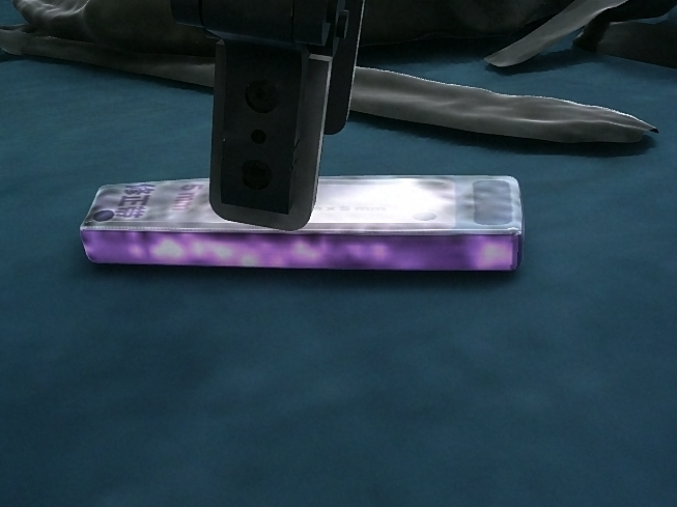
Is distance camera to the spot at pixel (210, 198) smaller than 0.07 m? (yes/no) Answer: no
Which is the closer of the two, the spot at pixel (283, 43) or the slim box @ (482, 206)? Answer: the spot at pixel (283, 43)
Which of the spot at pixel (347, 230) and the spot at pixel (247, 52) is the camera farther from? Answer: the spot at pixel (347, 230)
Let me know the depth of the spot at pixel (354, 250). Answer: 0.185 m
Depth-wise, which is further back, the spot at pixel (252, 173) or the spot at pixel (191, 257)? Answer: the spot at pixel (191, 257)
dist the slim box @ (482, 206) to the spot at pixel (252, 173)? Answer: 0.063 m
